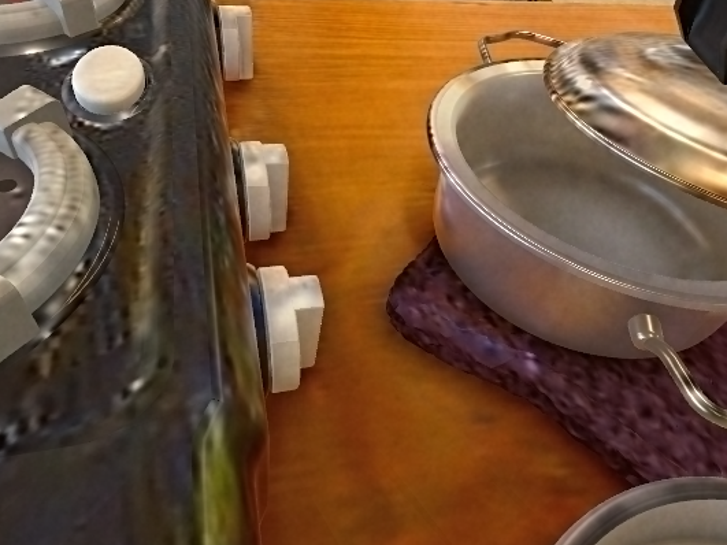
- How far does the camera sit from the white stove button at (107, 74)?
- ~130 mm
- The spot at pixel (457, 384) vs the spot at pixel (240, 414): is the first one farther from the camera? Write 1 for yes and 0 for no.
- 1
- For this image, is the camera closer to the spot at pixel (112, 525) or not, when compared with the spot at pixel (590, 4)? Write 1 for yes and 0 for no.
- 1
- How far is the spot at pixel (696, 182) from where the picture was taken?
- ~109 mm
- What's the camera's distance to the spot at pixel (381, 7)?
- ~296 mm
- Give me the depth of the spot at pixel (356, 77).
- ~237 mm
